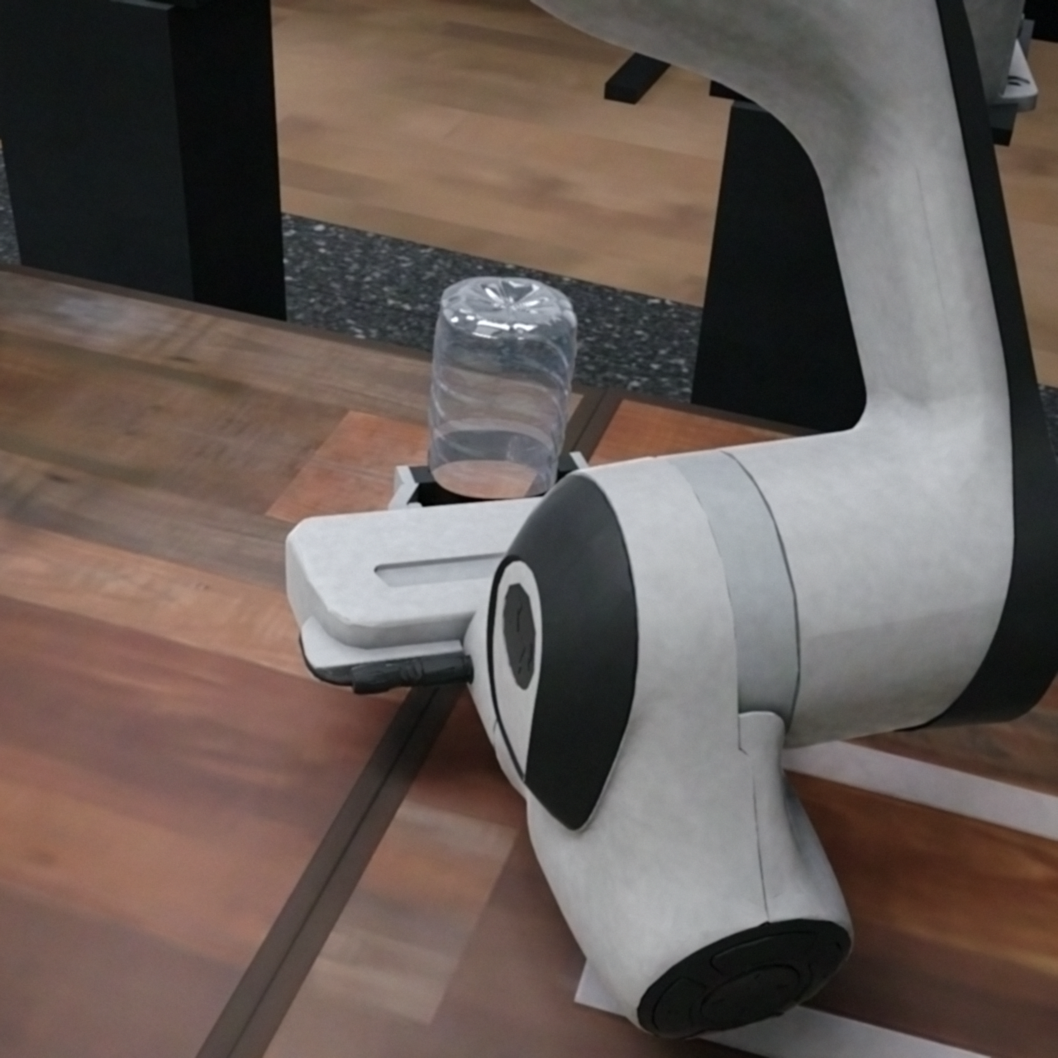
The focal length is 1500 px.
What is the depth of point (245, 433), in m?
0.822
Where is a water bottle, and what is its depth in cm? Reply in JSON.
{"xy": [498, 337], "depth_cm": 60.6}
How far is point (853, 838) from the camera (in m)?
0.610
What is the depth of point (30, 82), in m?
1.001
